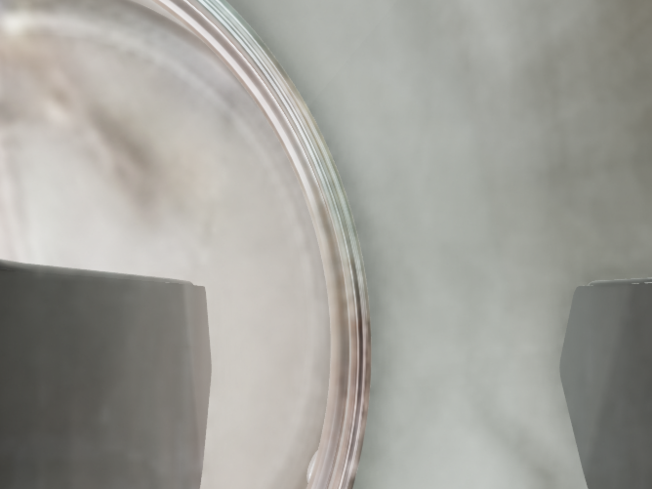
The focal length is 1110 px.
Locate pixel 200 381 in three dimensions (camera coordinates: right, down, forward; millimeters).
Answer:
(-11, 13, 102)

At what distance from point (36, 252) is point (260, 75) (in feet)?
0.164

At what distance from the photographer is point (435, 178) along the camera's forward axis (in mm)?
144

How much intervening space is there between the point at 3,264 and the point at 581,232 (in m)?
0.106

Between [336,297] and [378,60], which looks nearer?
[336,297]

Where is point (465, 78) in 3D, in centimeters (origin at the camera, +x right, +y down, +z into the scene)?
(1.8, -2.1, 14.4)

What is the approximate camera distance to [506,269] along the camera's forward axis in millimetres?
143

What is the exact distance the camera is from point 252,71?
0.393 ft

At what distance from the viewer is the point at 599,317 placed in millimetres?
98

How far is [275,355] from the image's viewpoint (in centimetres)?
14.7

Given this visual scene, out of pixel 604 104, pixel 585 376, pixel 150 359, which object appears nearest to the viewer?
pixel 150 359

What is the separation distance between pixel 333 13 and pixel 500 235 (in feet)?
0.119

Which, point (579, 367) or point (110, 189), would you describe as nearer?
point (579, 367)

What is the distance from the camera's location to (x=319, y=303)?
14.6 centimetres

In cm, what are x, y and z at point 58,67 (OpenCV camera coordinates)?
(-3.6, -2.4, 15.1)

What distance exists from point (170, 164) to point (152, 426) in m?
0.076

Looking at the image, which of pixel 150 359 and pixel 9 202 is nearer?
pixel 150 359

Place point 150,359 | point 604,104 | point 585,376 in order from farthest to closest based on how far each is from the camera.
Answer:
point 604,104 > point 585,376 > point 150,359

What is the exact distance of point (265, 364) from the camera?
148 millimetres

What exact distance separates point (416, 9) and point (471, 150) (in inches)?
0.77

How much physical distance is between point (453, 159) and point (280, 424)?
0.136ft

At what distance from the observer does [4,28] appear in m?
0.152

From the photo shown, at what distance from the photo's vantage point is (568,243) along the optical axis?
0.142 metres
